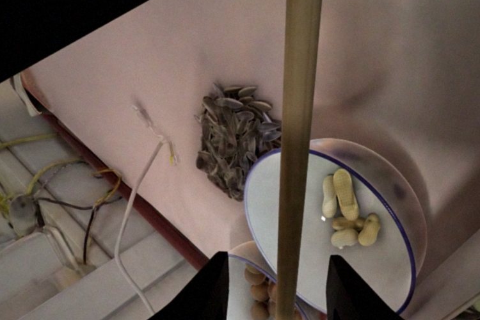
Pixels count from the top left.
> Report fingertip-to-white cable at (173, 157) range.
It's 36.8 cm.
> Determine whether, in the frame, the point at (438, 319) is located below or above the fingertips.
In the frame, the point at (438, 319) is below the fingertips.
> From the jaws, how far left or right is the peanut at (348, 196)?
Around 5.3 cm to the right.
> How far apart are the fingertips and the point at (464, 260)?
16.0 cm away.
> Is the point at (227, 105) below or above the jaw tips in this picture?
In the picture, the point at (227, 105) is above the jaw tips.
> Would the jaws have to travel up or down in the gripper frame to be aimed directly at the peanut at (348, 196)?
Go down.
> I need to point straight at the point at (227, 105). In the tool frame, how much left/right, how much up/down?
Move 4.4 cm to the left and 4.0 cm down.
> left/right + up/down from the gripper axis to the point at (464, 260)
The in-plane displacement from the gripper axis to the point at (464, 260) amounts to 10.7 cm to the right and 7.6 cm down.
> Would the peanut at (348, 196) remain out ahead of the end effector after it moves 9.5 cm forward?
yes
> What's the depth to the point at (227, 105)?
Looks like 34.9 cm.
